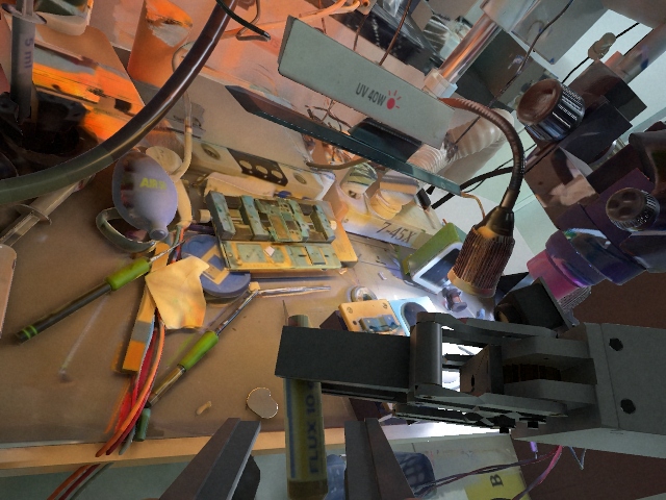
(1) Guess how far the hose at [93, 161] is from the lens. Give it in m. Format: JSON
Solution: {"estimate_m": 0.338}
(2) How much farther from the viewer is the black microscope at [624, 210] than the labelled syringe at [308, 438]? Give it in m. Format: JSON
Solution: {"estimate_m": 0.140}
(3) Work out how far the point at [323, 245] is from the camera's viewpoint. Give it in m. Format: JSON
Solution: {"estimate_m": 0.513}
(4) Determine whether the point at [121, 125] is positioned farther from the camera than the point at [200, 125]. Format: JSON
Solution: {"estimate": false}
